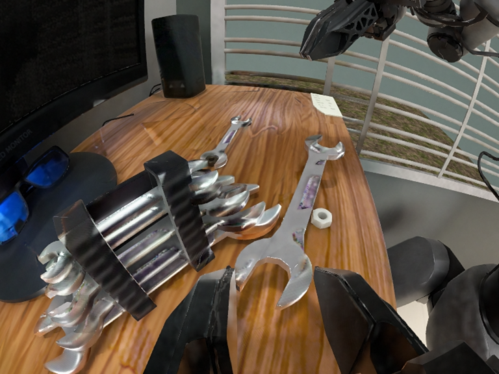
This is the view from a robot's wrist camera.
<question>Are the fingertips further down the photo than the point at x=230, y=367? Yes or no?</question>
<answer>No.</answer>
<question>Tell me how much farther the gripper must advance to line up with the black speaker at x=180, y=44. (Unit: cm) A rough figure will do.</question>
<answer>Looks like 25 cm.</answer>
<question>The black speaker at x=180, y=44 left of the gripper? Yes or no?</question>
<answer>Yes.</answer>
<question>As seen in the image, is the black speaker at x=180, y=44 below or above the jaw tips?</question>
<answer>In the image, the black speaker at x=180, y=44 is above the jaw tips.</answer>
